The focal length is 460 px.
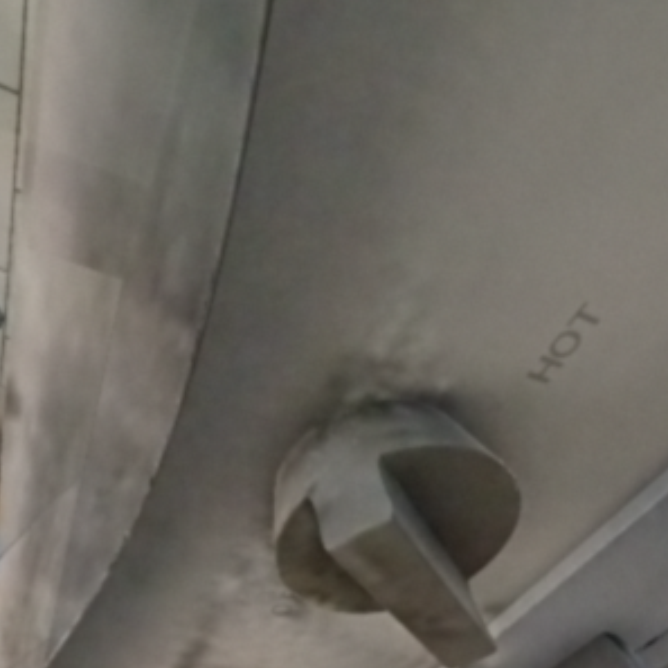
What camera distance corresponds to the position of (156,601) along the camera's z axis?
81mm

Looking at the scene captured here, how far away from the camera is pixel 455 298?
0.231 ft

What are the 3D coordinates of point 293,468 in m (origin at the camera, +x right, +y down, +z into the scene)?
(-0.007, 0.023, 0.068)

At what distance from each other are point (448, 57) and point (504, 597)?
11.1cm

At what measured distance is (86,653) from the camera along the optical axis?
8.3cm

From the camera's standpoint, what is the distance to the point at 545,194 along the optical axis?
0.223 feet

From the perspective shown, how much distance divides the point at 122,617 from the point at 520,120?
0.351ft

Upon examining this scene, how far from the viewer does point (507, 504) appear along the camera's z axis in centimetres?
7.0

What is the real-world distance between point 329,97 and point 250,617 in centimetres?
9.6

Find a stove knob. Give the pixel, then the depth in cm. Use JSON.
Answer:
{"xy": [403, 493], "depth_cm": 6.3}

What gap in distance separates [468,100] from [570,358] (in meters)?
0.042

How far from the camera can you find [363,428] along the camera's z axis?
0.066m

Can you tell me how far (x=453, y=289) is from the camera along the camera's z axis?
70mm

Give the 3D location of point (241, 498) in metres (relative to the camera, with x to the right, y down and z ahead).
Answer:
(-0.018, 0.031, 0.075)

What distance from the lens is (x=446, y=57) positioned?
0.193 feet
